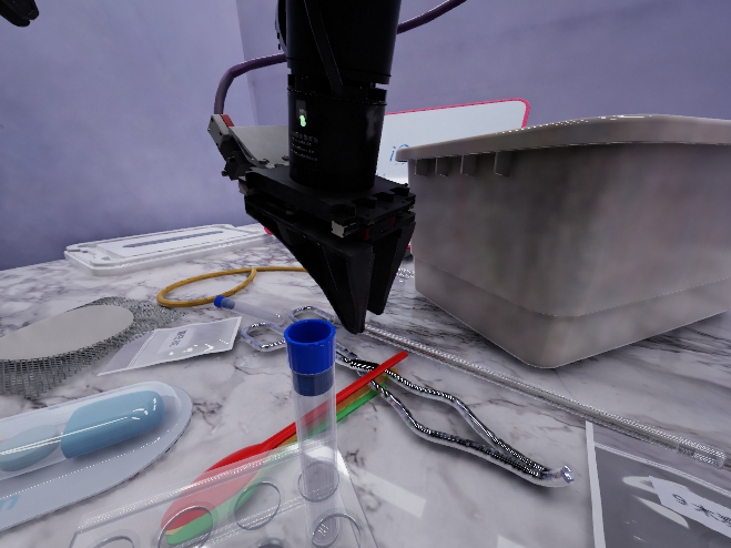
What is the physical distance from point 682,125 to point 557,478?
15.6 centimetres

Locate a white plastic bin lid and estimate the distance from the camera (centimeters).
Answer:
[135,246], 49.5 centimeters

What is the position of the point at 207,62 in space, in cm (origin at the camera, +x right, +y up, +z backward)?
(-38.1, 50.3, -74.3)

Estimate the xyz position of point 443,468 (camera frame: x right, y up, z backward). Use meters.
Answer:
(0.035, -0.090, -0.130)

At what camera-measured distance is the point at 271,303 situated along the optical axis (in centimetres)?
31.1

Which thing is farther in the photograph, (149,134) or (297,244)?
(149,134)

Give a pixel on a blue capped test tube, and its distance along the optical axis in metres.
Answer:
(263, 314), 0.264 metres

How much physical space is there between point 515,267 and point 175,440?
214mm

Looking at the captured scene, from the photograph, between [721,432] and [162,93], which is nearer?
[721,432]

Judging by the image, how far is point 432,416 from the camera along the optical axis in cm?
16.0

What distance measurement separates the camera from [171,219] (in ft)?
2.239

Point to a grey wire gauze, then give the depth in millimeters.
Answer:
[36, 342], 216 millimeters

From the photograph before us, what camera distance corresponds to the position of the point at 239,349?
8.92 inches

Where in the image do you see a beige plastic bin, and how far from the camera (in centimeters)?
(587,200), 14.8 centimeters

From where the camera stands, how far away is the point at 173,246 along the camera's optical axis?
1.622 feet

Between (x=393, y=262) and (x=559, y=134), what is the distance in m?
0.118

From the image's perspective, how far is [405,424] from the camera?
0.155m

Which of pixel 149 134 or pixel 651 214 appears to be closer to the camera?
pixel 651 214

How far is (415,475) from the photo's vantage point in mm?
127

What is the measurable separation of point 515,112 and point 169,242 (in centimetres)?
61.8

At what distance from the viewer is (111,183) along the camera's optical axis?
1.917 feet
